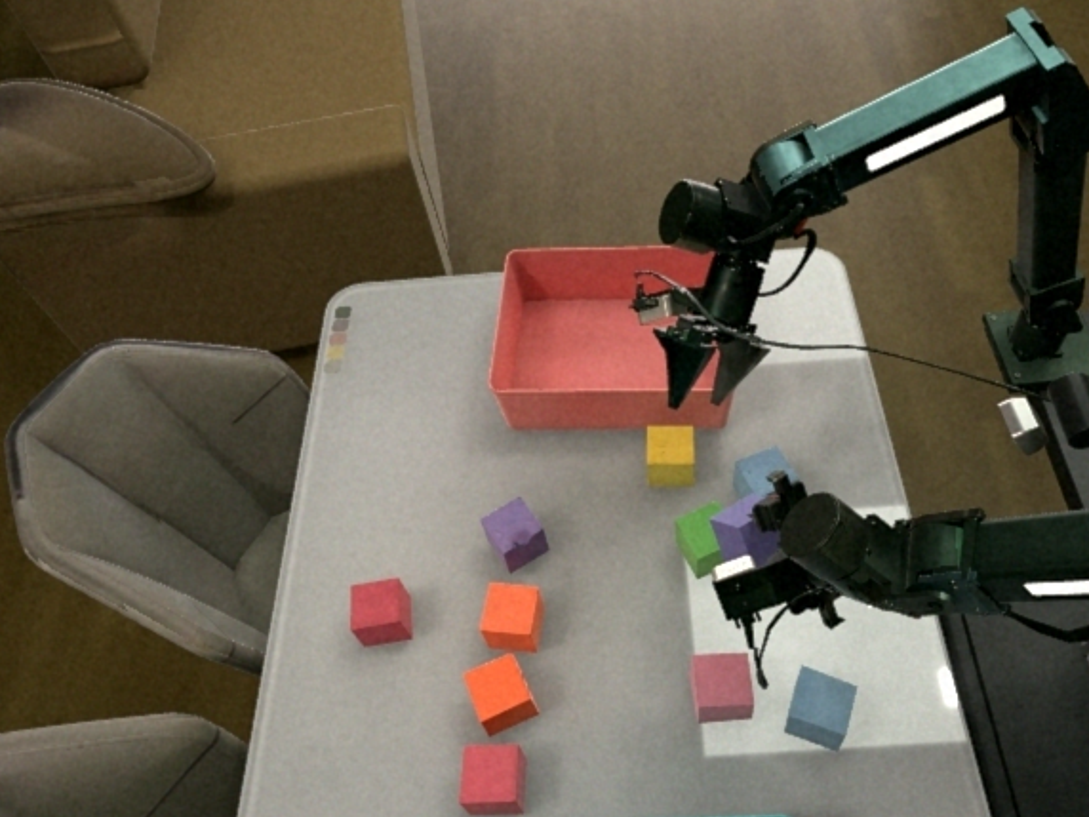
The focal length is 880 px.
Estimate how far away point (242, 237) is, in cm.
194.3
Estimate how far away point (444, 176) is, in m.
2.66
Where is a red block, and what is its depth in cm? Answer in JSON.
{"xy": [495, 791], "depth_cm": 90.7}
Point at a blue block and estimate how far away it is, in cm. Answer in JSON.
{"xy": [819, 709], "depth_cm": 92.8}
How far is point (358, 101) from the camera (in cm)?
222.0
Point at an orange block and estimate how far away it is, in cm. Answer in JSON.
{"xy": [495, 688], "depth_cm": 96.4}
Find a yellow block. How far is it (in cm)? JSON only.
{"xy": [676, 459], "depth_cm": 110.9}
